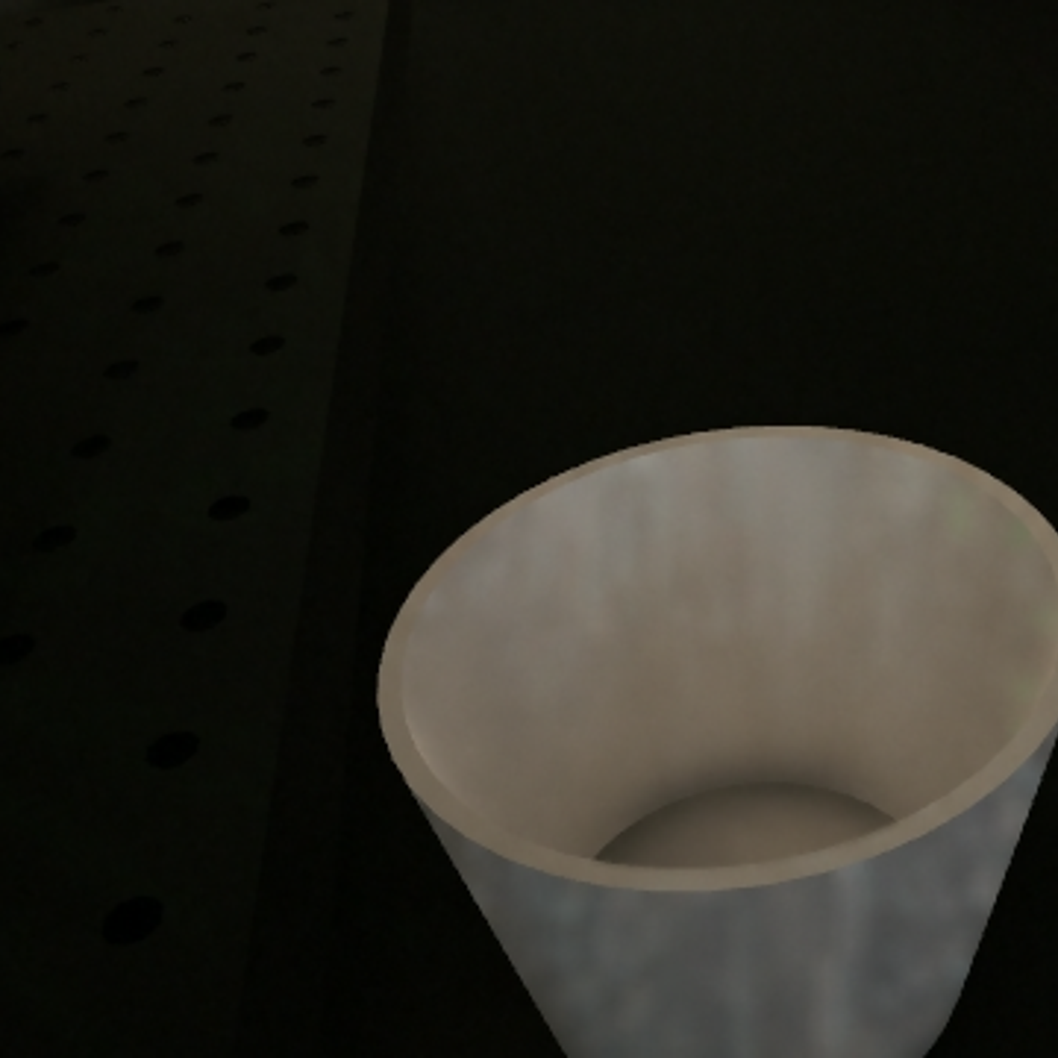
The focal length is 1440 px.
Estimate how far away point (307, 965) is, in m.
0.153
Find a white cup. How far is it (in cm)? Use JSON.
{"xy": [818, 865], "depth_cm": 10.1}
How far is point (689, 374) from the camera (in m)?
0.249
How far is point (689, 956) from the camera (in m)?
0.108
